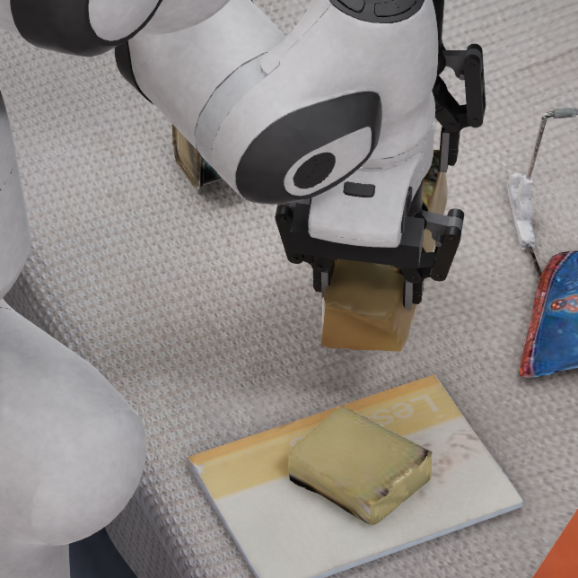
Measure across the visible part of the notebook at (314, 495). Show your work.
Actual size ≈ 21.1 cm
Endpoints: (226, 528), (478, 437)
Size in the image = √((478 - 226)² + (528 - 437)²) = 268 px
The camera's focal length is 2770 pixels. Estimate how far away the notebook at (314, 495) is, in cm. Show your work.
Depth = focal length · actual size / size in the image = 2770 · 21.1 / 268 = 218.1 cm
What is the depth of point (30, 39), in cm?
144.1
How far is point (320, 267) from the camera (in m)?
2.050
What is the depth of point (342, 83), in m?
1.803
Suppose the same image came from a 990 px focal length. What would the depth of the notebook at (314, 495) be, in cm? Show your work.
Depth = focal length · actual size / size in the image = 990 · 21.1 / 268 = 77.9 cm
